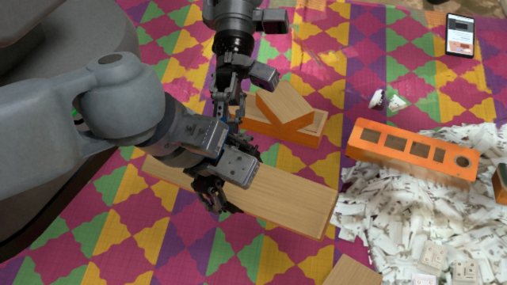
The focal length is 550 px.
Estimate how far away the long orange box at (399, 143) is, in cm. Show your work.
Actual span ≈ 24.0 cm
Edge pixels: (352, 129), (477, 166)
Span in pixels = √((477 − 352)² + (166 − 129)²) = 130 px
Distance = focal length × actual span / span in pixels = 550 × 24.0 / 130 = 101.5 cm
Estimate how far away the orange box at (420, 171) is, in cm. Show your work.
Actual span ≈ 24.1 cm
Edge pixels: (346, 150), (472, 187)
Span in pixels = √((472 − 346)² + (187 − 150)²) = 131 px
Distance = focal length × actual span / span in pixels = 550 × 24.1 / 131 = 101.2 cm
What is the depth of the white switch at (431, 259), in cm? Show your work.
Actual span ≈ 5.5 cm
Edge pixels: (427, 272), (437, 243)
Span in pixels = √((437 − 427)² + (272 − 243)²) = 31 px
Distance = focal length × actual span / span in pixels = 550 × 5.5 / 31 = 97.6 cm
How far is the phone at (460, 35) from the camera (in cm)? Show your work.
Actual span ≈ 7.4 cm
Edge pixels: (445, 35), (474, 36)
Span in pixels = √((474 − 445)² + (36 − 35)²) = 29 px
Distance = focal length × actual span / span in pixels = 550 × 7.4 / 29 = 140.3 cm
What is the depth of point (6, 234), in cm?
88.8
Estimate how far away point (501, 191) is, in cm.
99.4
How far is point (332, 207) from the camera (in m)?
0.798
